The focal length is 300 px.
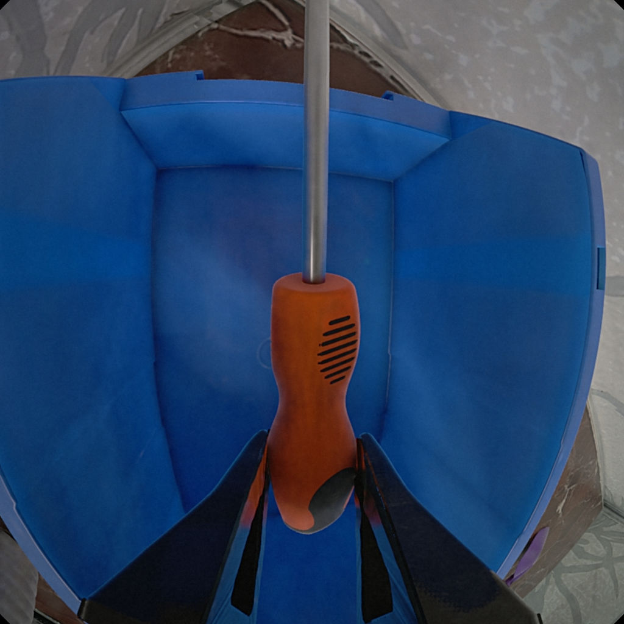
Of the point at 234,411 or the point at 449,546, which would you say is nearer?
the point at 449,546

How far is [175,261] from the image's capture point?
0.430ft

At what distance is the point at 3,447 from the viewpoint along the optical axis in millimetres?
30

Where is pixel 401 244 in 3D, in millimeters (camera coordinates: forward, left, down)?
(145, -45, -35)

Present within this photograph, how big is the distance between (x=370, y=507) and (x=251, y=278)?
0.110 meters

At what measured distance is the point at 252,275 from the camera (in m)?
0.140

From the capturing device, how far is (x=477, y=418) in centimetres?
9.3

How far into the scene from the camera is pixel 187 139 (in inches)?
3.97

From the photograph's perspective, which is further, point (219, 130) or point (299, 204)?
point (299, 204)

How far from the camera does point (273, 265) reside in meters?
0.141

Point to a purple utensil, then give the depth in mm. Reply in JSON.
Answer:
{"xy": [525, 561], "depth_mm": 247}

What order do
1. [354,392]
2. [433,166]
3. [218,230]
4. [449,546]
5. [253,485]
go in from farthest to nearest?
[354,392] → [218,230] → [433,166] → [253,485] → [449,546]

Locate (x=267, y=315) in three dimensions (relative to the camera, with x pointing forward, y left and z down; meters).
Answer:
(0.144, 0.022, 0.002)

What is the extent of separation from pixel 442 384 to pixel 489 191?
0.258 ft

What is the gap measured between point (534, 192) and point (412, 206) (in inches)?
2.78

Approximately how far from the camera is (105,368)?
0.081m

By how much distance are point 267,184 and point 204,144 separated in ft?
0.125

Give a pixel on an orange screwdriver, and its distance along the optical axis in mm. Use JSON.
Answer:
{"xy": [308, 304], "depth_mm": 60}

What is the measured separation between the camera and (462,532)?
0.088 m
